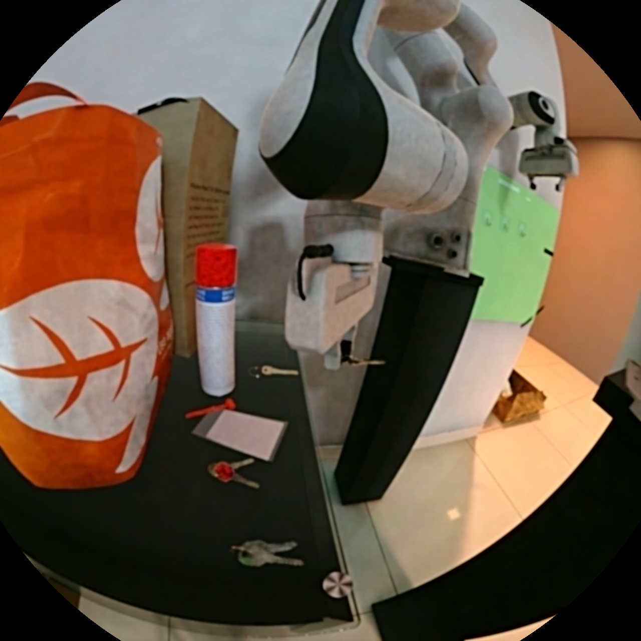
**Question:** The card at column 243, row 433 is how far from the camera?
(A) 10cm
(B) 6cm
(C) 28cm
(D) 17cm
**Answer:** C

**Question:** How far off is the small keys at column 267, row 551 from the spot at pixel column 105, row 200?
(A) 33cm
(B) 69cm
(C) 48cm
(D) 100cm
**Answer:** A

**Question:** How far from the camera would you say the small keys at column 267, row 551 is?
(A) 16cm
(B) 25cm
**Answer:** A

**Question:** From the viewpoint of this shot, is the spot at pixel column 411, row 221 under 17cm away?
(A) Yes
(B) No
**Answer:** B

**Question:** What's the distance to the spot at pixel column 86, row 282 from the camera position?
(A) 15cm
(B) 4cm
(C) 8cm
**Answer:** A

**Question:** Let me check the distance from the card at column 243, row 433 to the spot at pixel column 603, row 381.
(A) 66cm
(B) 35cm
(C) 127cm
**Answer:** B

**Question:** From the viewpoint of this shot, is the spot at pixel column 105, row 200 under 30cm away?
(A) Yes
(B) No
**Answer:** A

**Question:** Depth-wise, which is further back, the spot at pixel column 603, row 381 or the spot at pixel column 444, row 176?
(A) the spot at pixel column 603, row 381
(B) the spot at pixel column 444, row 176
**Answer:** B

